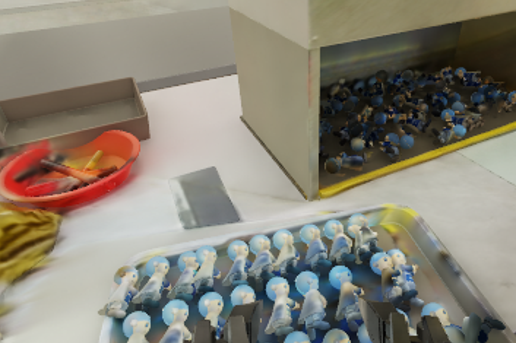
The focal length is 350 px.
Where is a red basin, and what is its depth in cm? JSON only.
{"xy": [100, 171], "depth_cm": 55.2}
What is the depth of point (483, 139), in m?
0.620
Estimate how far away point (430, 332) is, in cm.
12.8
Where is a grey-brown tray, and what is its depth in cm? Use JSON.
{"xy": [53, 110], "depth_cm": 76.0}
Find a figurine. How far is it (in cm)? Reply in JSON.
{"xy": [407, 285], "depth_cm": 35.4}
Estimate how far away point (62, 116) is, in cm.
75.4
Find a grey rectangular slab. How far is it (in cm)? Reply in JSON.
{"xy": [202, 186], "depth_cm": 54.0}
